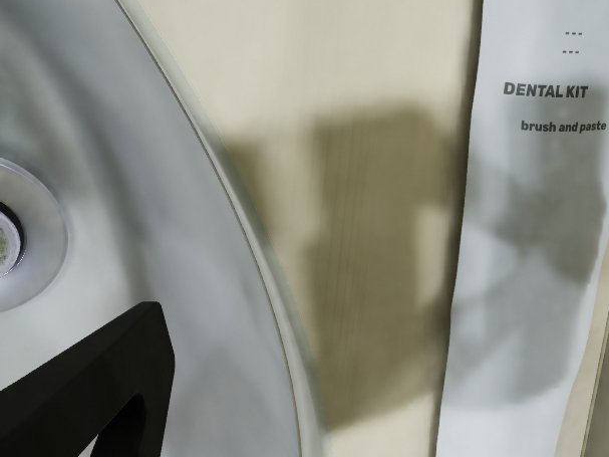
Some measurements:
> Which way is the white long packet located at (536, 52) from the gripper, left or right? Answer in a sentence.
The answer is right.
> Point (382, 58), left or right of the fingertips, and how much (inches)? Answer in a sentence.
I'd say 0.3 in to the left.
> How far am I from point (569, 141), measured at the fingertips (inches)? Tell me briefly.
1.7 in, roughly.
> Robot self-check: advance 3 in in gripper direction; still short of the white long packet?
No
